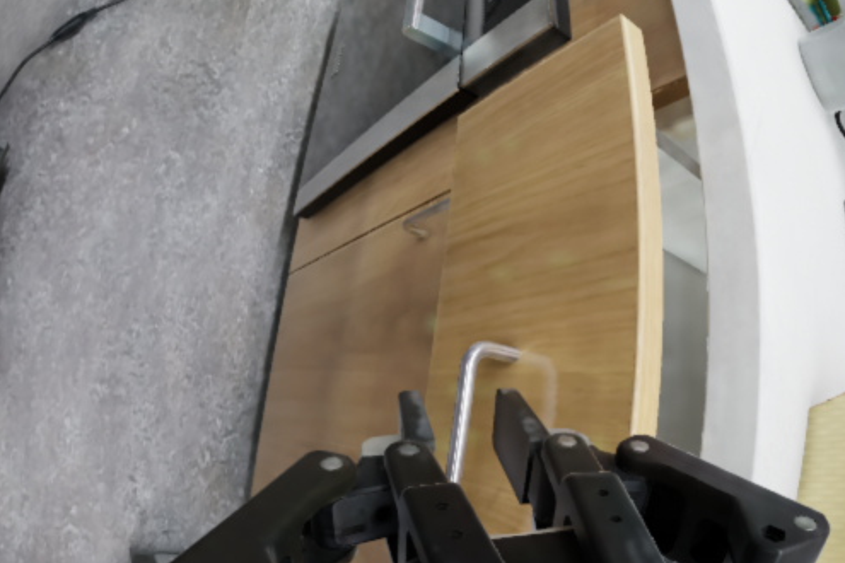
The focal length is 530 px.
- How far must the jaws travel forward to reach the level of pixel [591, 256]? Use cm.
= 6.6
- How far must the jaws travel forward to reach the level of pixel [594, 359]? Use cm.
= 4.2
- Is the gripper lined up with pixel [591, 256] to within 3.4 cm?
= No.
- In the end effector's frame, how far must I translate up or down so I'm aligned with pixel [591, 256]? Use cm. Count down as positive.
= -4.3
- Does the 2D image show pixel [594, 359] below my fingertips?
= No.
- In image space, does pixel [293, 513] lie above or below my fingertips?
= Below.
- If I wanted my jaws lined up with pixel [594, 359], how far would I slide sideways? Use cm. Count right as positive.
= +6.8
